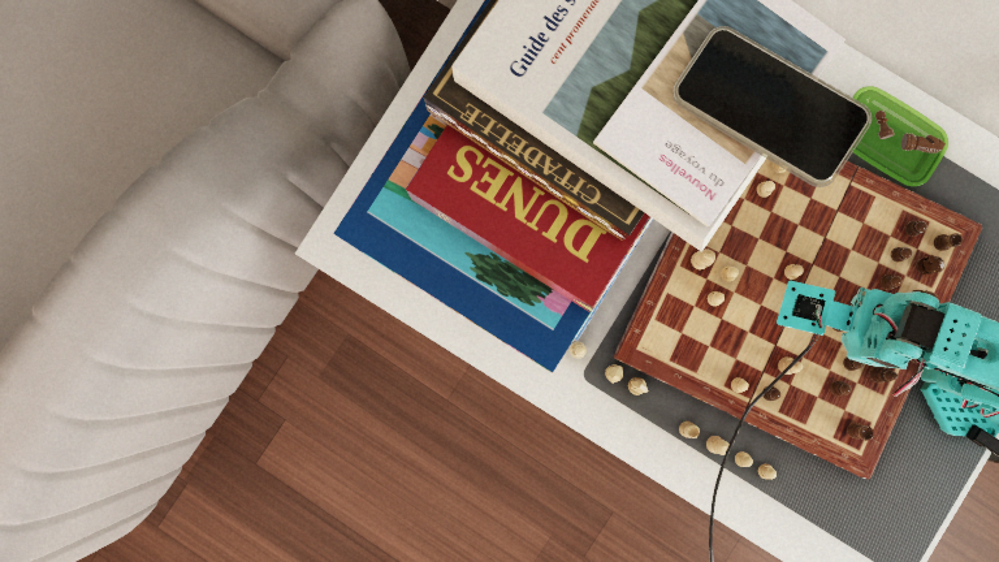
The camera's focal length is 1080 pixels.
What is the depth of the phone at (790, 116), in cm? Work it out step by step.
Actual span ≈ 13.6 cm
Edges: (692, 57), (851, 153)
Span in the image = √((851 − 692)² + (153 − 57)²) = 186 px
Distance from the camera = focal length × actual span / span in the image = 1080 × 13.6 / 186 = 79.0 cm
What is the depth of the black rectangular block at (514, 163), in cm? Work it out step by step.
Actual span ≈ 19.9 cm
Edges: (425, 104), (624, 237)
Span in the image = √((624 − 425)² + (237 − 104)²) = 239 px
Distance from the camera = focal length × actual span / span in the image = 1080 × 19.9 / 239 = 89.9 cm
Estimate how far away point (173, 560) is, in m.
1.848
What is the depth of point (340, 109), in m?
1.274
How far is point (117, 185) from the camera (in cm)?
144.4
